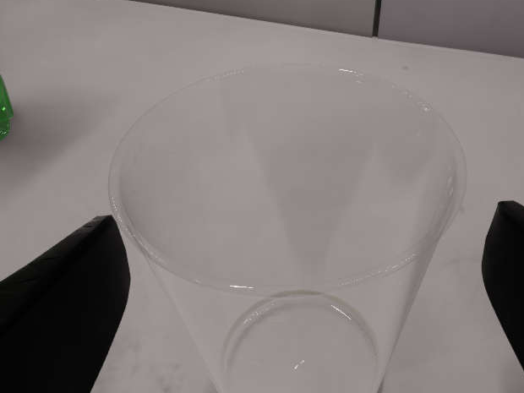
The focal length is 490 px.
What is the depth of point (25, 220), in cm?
22.0
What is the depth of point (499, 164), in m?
0.252
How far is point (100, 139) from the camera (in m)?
0.265
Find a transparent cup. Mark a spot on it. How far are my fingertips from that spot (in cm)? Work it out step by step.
Where the fingertips would meet: pixel (308, 241), depth ≈ 12.3 cm
Transparent cup: pixel (247, 204), depth ≈ 15.6 cm
Forward = object depth - fingertip depth = 15.6 - 12.3 = 3.3 cm
Right of the fingertips ≈ -2.0 cm
Down from the fingertips ≈ -0.7 cm
Total distance = sqrt(forward^2 + right^2 + down^2) = sqrt(3.3^2 + (-2.0)^2 + (-0.7)^2) = 3.9 cm
